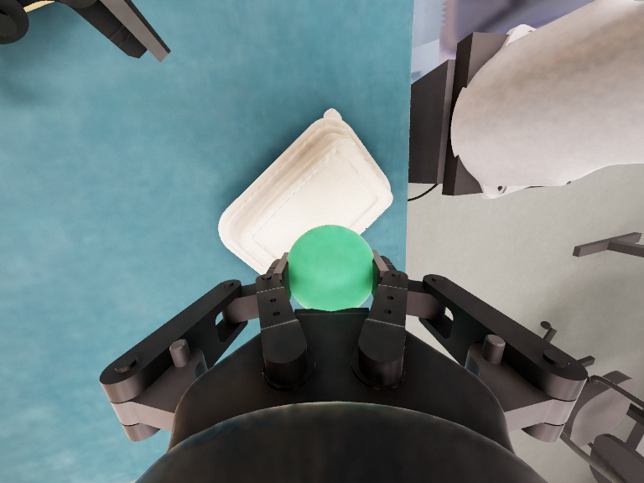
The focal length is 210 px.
Compute the depth of pixel [248, 214] in camera coordinates. approximately 20.5 cm
I'd like the distance from the camera to the green ball seen at [333, 253]. approximately 11.9 cm
how far pixel [296, 463] from the green ball seen at [333, 253] approximately 9.9 cm
How far from the camera would you say pixel [163, 345] is? approximately 7.0 cm
distance from pixel [55, 306] to pixel [38, 30]? approximately 25.1 cm
From the camera's point of view, is pixel [55, 306] more than 17 cm away? yes
Find the distance between pixel [433, 94] and the camera. approximately 27.3 cm
